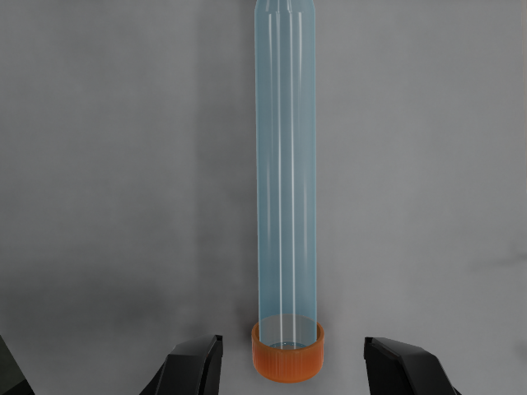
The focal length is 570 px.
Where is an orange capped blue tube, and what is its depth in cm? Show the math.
Pixel: (275, 150)
Edge pixels: (256, 174), (316, 174)
Span in the image = 316 - 256 = 60 px
Real span ~ 1.5 cm
Depth = focal length * real span / span in the image = 570 * 1.5 / 60 = 14.2 cm
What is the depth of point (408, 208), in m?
0.164
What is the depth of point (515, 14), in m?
0.147
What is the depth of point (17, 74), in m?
0.146
